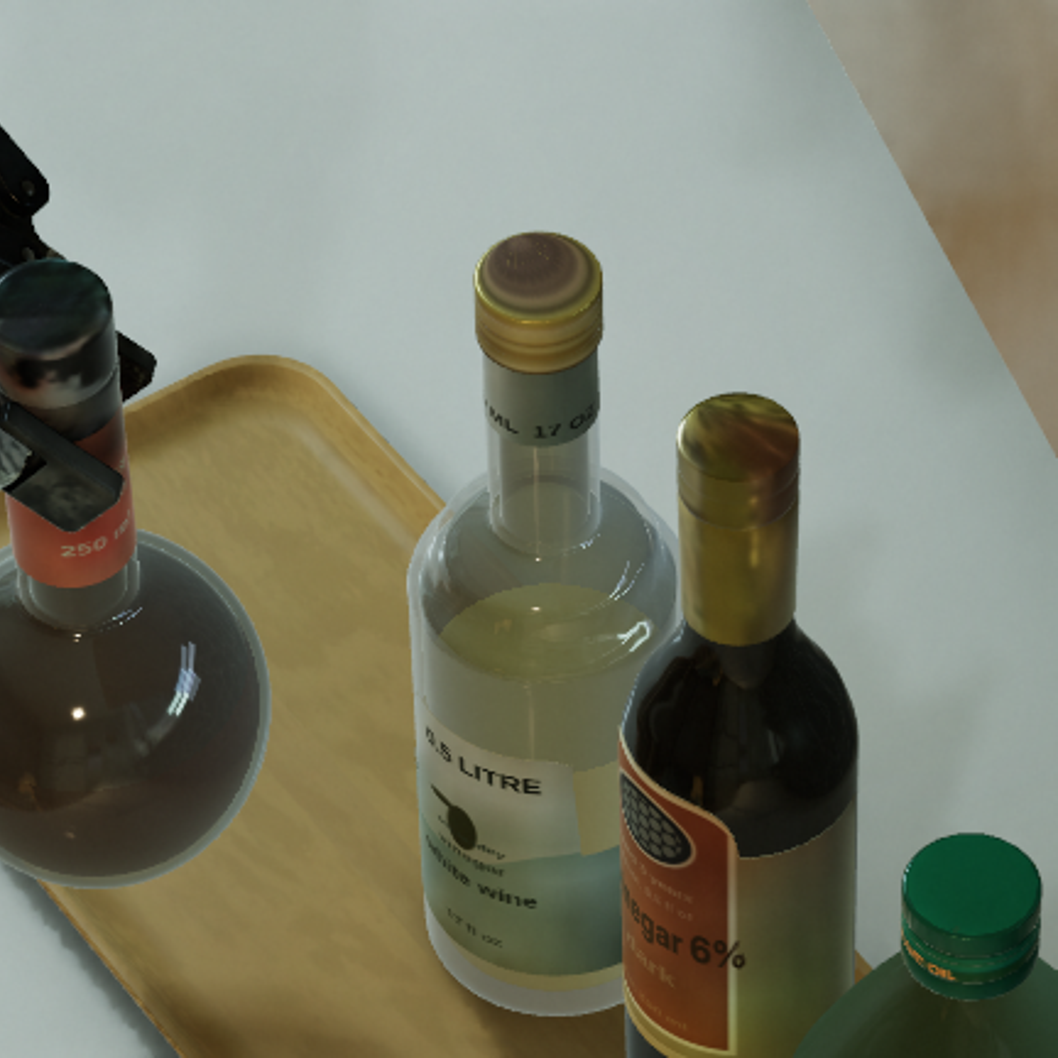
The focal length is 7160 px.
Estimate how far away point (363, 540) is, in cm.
199.0
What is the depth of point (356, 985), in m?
1.88
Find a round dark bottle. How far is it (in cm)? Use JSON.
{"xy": [91, 740], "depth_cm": 179.5}
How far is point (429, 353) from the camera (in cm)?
204.4
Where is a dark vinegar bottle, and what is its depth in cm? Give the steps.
Position in the image: (745, 780)
Edges: (620, 773), (859, 773)
Apparent size = 859 - 620 = 239 px
True size: about 5.9 cm
Depth = focal length * true size / apparent size = 7160 * 5.9 / 239 = 176.8 cm
